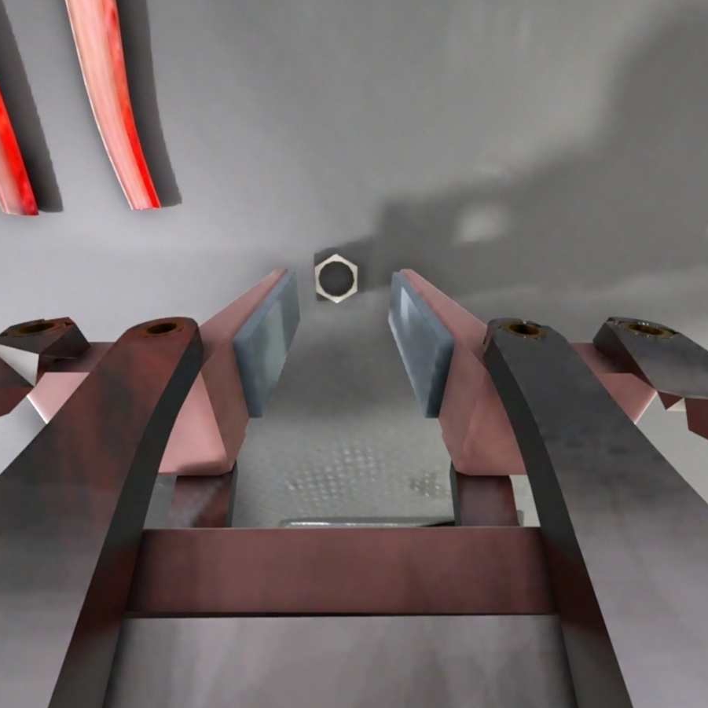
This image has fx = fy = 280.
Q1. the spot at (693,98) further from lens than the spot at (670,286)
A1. No.

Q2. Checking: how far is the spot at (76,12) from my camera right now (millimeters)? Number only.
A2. 75

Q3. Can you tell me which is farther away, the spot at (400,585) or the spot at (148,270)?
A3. spot at (148,270)

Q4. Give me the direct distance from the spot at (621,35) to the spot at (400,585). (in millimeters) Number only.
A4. 158

